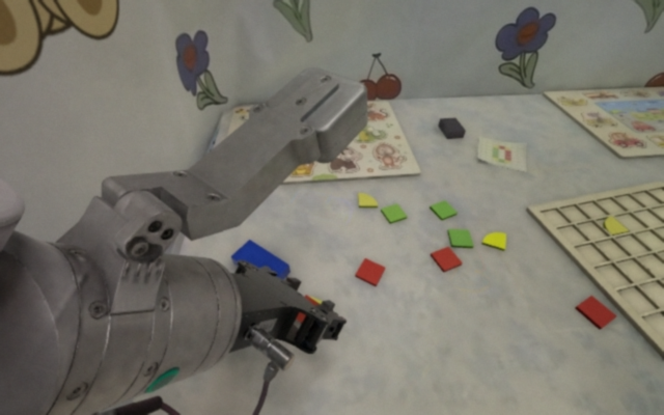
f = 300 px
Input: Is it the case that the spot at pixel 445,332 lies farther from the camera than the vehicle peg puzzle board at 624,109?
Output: no
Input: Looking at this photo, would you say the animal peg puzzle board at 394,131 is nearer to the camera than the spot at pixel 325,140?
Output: no
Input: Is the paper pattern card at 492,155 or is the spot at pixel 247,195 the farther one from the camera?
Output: paper pattern card at 492,155
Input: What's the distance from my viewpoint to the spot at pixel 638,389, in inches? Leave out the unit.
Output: 10.3
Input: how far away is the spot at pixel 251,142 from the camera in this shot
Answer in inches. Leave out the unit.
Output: 5.4
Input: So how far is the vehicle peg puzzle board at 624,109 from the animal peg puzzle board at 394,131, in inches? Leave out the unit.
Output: 18.0
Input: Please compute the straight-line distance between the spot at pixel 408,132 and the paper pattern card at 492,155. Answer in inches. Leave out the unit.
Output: 5.6
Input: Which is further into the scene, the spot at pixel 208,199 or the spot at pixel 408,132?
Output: spot at pixel 408,132
